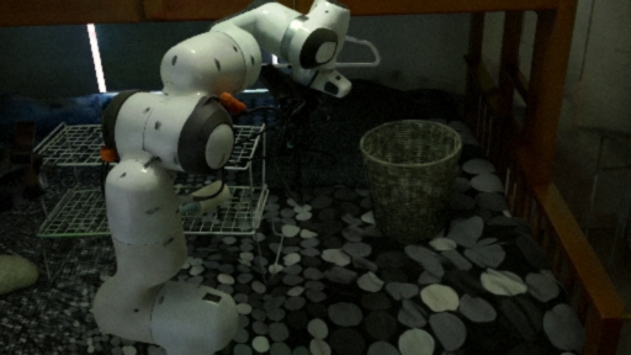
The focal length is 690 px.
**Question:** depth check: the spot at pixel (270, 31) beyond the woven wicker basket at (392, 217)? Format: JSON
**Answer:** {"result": false}

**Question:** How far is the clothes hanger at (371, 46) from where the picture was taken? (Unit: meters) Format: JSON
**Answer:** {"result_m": 1.79}

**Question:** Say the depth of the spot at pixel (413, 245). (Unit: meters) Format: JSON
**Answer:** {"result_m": 1.93}

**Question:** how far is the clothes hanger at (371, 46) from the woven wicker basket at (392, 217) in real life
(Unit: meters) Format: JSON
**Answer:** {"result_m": 0.48}

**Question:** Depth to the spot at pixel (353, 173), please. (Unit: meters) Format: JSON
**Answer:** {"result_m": 2.24}

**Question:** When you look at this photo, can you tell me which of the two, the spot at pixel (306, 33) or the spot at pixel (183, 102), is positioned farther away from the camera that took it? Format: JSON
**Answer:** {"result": "spot at pixel (306, 33)"}

